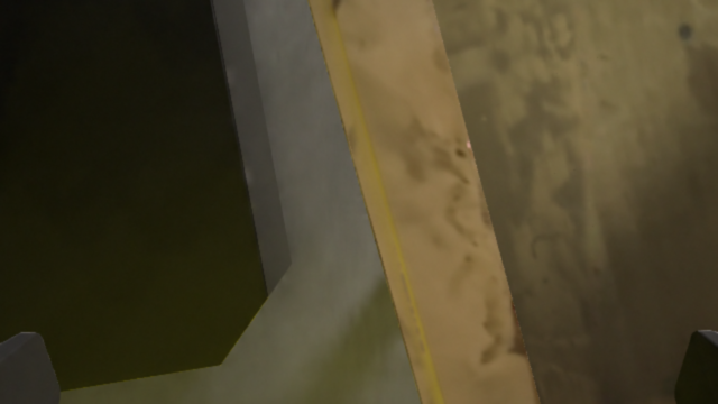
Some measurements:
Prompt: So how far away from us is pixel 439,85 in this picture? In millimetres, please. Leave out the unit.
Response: 162

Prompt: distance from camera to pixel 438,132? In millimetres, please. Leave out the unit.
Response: 163

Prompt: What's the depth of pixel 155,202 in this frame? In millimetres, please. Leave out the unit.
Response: 698

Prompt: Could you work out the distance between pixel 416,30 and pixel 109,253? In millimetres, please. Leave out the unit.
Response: 612

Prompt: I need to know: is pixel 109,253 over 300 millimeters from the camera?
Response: yes

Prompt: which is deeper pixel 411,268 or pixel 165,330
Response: pixel 165,330

